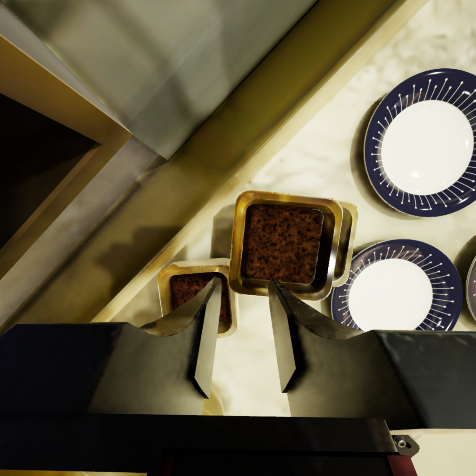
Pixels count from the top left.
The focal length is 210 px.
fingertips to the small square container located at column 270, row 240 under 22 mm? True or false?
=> False.
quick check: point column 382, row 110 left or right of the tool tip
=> The answer is right.
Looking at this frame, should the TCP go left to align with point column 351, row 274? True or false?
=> False.
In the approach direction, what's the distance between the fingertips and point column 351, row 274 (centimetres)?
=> 5.9 cm along the approach axis.
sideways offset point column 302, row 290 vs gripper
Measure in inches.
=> It's 2.1 in to the right.
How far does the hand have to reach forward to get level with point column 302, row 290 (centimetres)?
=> It's 1.7 cm.
